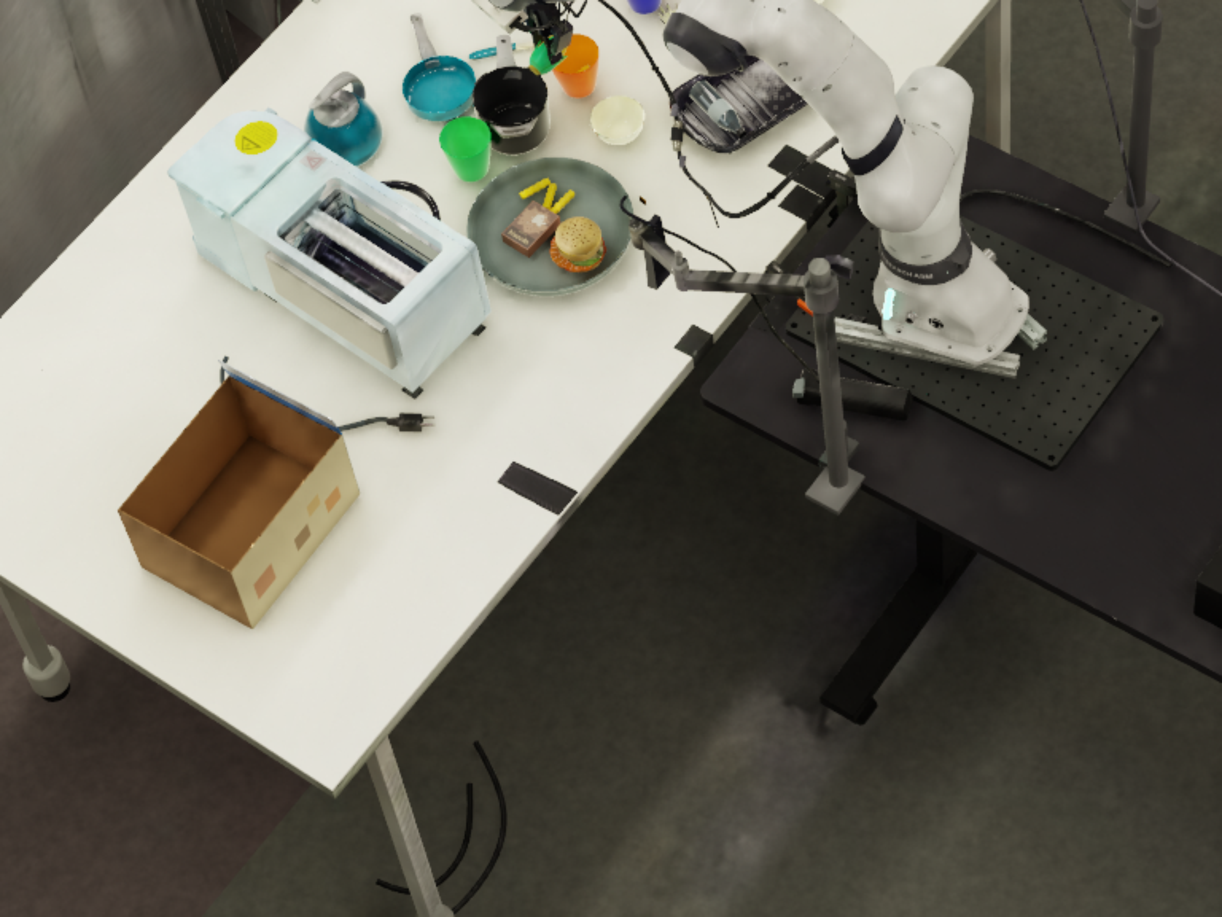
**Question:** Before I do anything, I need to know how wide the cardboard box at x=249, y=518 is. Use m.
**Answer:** 0.25 m

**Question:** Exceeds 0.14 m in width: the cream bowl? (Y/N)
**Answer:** N

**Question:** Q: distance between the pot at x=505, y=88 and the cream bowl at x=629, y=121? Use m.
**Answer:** 0.20 m

